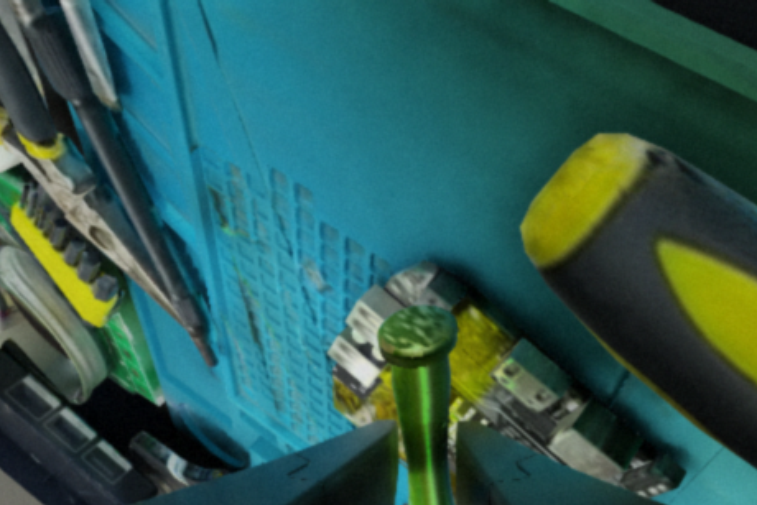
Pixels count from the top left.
The left/right displacement of the needle nose pliers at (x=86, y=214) relative to the tool tip is 108 millimetres to the left.
To be in line with the black precision screwdriver at (x=46, y=46), the fingertips should slide 97 millimetres to the left.
The approach depth from the fingertips to the needle nose pliers is about 93 millimetres.
The gripper's remaining advance to be level with the black precision screwdriver at (x=46, y=46) is 66 millimetres.
